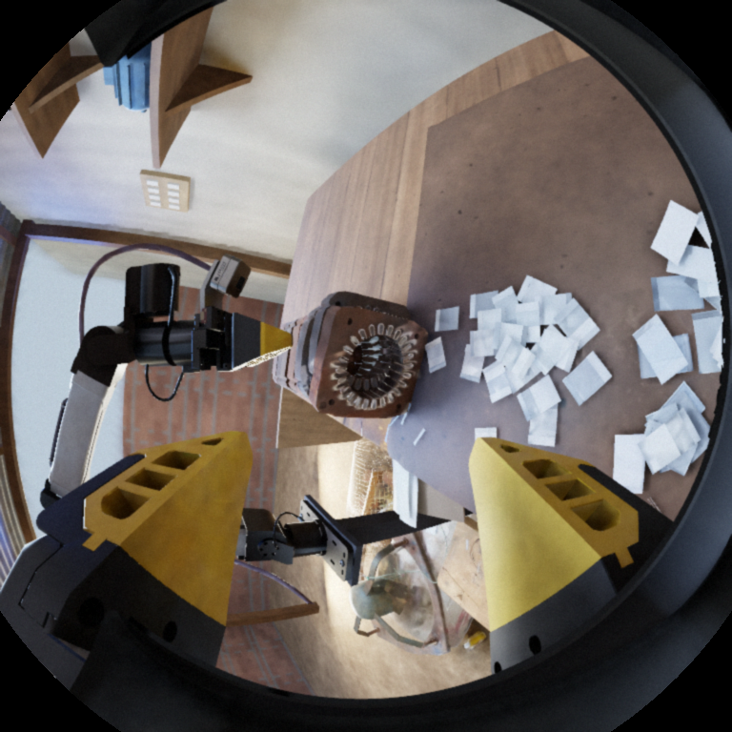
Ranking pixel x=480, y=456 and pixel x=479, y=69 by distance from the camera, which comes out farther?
pixel x=479, y=69
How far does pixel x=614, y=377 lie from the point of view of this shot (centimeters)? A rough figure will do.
17 centimetres
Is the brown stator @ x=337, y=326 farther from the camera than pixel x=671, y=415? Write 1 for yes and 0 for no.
1
